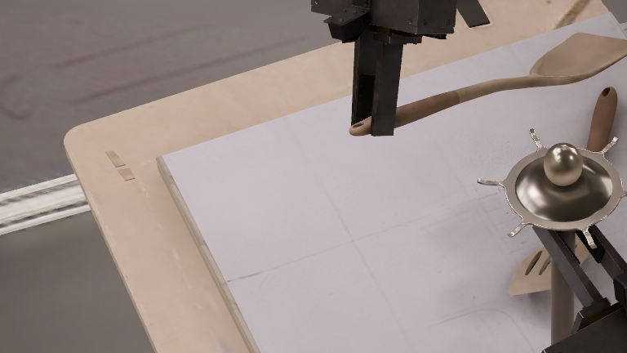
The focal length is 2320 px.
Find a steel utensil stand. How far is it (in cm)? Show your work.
Location: (561, 173)
Opposite edges: (479, 183), (621, 198)
Size in pixels = √((621 - 479)² + (198 - 183)²) = 143 px
Real size ≈ 10.9 cm
Depth = focal length · real size / size in pixels = 2320 · 10.9 / 143 = 176.8 cm
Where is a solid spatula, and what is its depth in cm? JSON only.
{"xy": [590, 50], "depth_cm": 230.1}
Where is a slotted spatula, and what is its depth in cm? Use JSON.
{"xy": [518, 285], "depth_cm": 218.1}
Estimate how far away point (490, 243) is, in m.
2.262
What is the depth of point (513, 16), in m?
2.517
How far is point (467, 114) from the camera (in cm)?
238.9
